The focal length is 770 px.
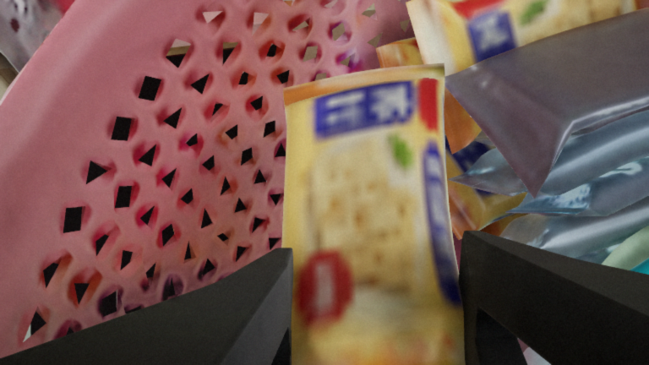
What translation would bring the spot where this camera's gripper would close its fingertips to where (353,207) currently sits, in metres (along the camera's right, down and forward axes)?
(-0.003, -0.011, 0.008)

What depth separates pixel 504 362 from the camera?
109mm

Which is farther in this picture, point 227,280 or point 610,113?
point 610,113

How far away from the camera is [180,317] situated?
0.071 metres

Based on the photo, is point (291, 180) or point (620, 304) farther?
point (291, 180)

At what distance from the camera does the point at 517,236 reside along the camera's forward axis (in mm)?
257

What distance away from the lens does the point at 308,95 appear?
0.166 m

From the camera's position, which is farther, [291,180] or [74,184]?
[74,184]

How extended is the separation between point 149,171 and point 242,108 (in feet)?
0.131

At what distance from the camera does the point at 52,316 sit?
0.179 metres

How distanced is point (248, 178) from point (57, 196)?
80 mm

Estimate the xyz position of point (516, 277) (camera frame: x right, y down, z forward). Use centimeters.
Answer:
(2.3, 1.1, 9.1)

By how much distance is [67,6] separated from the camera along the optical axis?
0.454 meters

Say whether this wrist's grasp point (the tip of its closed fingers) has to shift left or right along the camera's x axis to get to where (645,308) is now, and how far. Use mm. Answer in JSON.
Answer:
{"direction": "right", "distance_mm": 17}

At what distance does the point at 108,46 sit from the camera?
7.15 inches

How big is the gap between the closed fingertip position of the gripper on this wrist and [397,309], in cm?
0.9

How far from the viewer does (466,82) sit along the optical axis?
0.760 ft

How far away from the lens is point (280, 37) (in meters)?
0.229

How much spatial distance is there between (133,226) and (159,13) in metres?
0.057

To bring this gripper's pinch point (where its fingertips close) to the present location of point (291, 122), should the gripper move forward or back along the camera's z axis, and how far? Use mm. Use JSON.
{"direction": "forward", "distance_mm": 28}

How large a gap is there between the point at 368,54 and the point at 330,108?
0.112 metres

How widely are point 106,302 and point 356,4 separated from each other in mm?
149

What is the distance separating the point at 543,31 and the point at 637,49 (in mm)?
30

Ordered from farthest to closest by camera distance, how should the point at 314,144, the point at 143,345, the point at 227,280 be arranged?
the point at 314,144, the point at 227,280, the point at 143,345

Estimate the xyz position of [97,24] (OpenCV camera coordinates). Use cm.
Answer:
(-5.3, -3.7, 18.0)

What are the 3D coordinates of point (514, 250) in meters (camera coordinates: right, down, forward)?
(0.024, 0.009, 0.097)

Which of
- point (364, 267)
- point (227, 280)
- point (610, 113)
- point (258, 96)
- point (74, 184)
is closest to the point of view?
point (227, 280)
